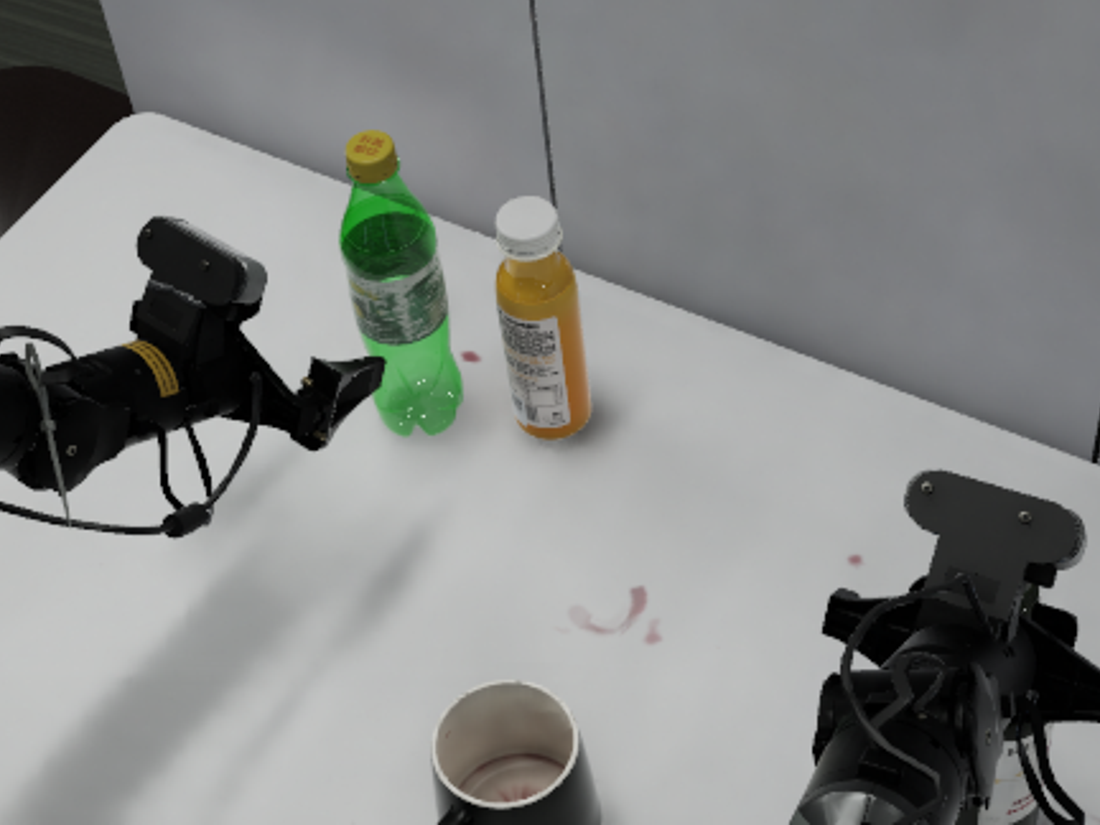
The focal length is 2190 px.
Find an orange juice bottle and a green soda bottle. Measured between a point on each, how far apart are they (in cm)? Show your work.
Orange juice bottle: pixel (558, 365), depth ≈ 140.3 cm
Green soda bottle: pixel (403, 258), depth ≈ 134.5 cm
Offset in the image plane ≈ 11.8 cm
Depth offset = 140.3 - 134.5 = 5.8 cm
Straight-line distance = sqrt(offset in the image plane^2 + depth offset^2) = sqrt(11.8^2 + 5.8^2) = 13.1 cm
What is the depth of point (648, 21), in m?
1.348
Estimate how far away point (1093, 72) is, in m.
1.178
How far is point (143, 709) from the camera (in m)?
1.360
